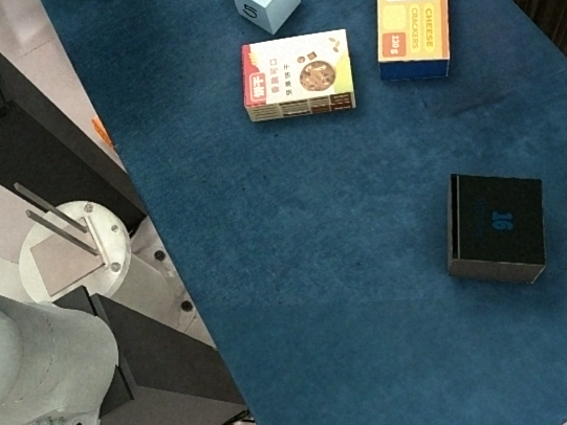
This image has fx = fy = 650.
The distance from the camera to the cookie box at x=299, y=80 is 880 mm.
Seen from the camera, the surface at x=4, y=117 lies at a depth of 1040 mm.
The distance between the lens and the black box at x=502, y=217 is 738 mm.
